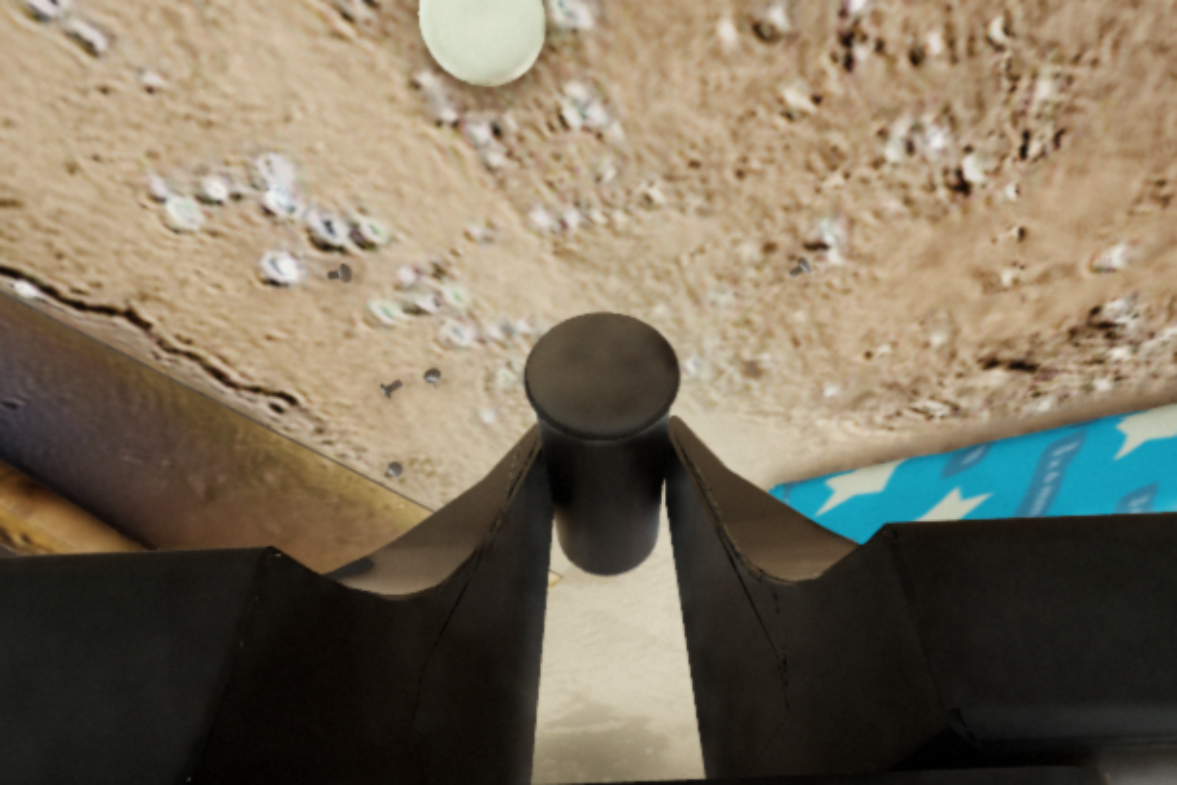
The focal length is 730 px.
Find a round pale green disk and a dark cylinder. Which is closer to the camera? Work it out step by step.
Round pale green disk: at (495, 43), depth ≈ 20.7 cm
Dark cylinder: at (579, 378), depth ≈ 11.7 cm
Depths: 11.7 < 20.7
Closer: dark cylinder
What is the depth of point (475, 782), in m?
0.081
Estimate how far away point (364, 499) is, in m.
0.302
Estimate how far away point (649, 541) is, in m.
0.155
